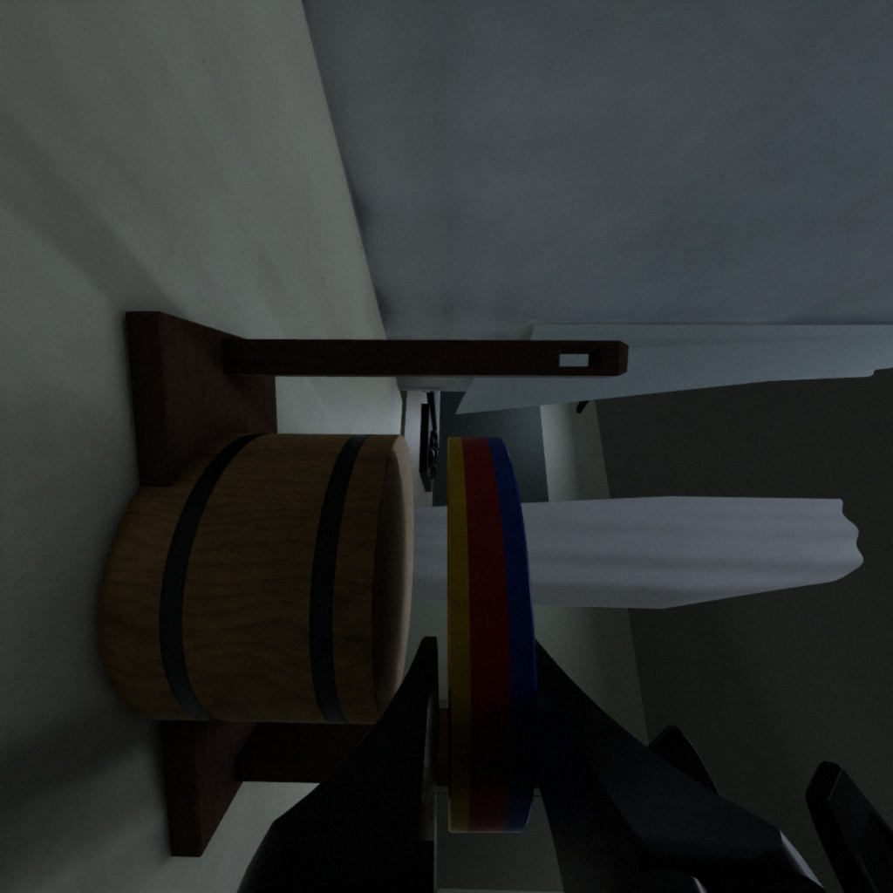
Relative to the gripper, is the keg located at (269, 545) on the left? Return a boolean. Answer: true
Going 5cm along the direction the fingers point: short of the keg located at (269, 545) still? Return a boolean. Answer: false
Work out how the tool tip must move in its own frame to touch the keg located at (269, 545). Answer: 7.3cm to the left, 2.8cm up, 2.5cm forward
